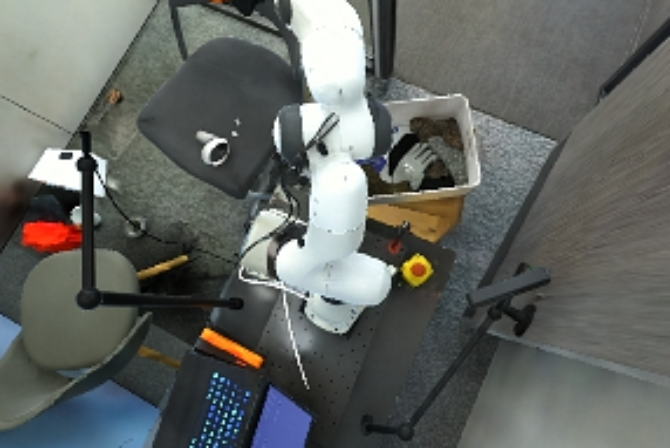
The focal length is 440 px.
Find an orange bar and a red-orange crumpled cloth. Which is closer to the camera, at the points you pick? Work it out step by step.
Orange bar: at (209, 334), depth ≈ 124.7 cm
Red-orange crumpled cloth: at (73, 240), depth ≈ 215.4 cm
Comparison: 124.7 < 215.4
Closer to the camera: orange bar
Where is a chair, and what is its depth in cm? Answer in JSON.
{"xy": [80, 336], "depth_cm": 164.2}
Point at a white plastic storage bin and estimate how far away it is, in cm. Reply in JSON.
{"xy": [404, 111], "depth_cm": 141.8}
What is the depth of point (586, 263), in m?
0.903
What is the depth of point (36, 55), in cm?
200.0
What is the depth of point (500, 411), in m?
1.559
